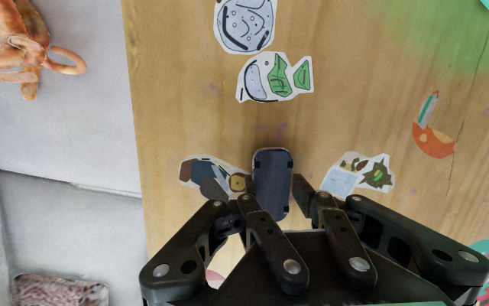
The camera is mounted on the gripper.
Sideways and up-down adjustment to point the claw at the surface at (182, 17), in centimetres?
7 centimeters to the left, 13 centimeters up
Which of the surface at (283, 141) and the surface at (373, 89) is closer to the fingertips of the robot arm?
The surface at (283, 141)
How far does the surface at (182, 17) lie from the point of view of this shot, in centimetres?
Approx. 13 centimeters
